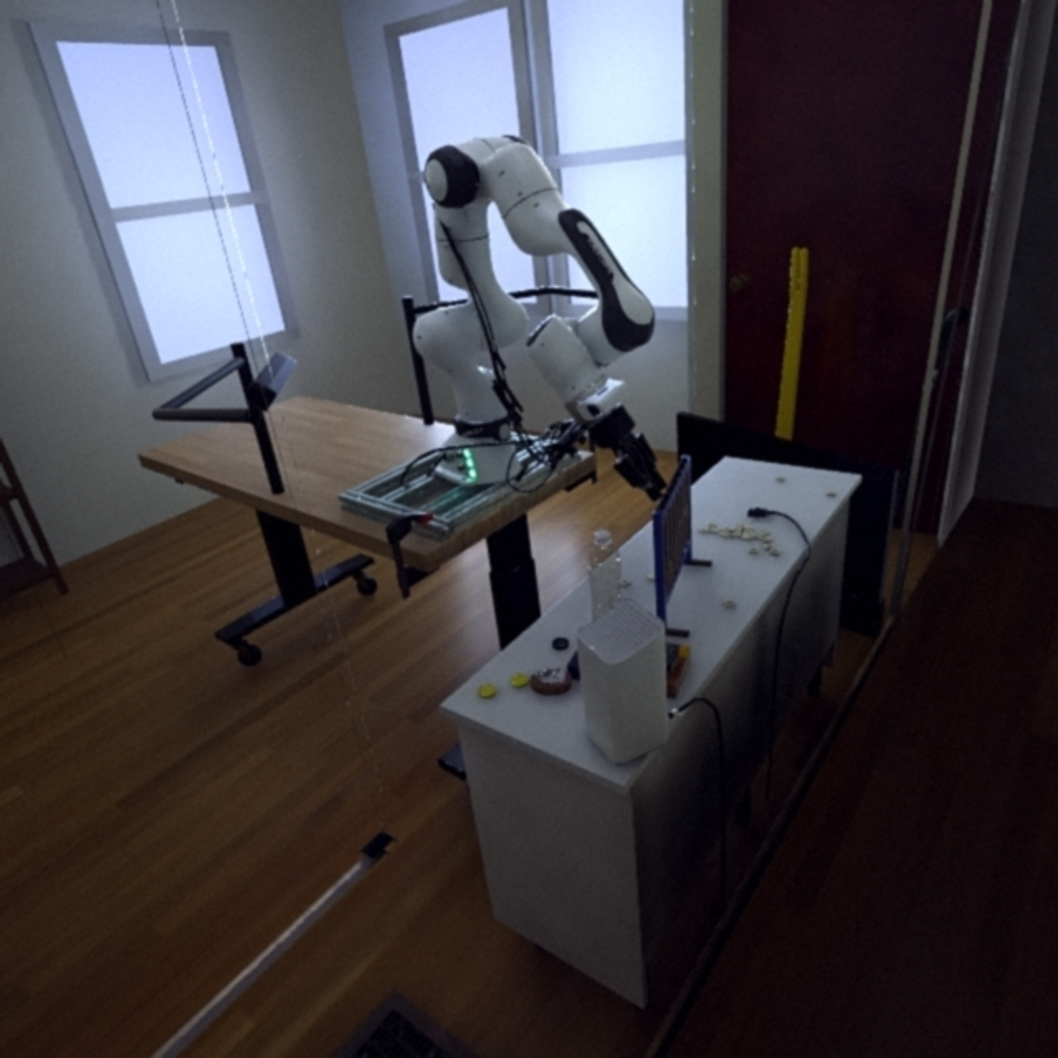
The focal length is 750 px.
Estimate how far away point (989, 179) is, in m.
2.306
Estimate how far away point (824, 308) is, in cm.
277.0
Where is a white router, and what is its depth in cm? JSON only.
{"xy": [612, 693], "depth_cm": 103.5}
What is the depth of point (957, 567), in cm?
264.0
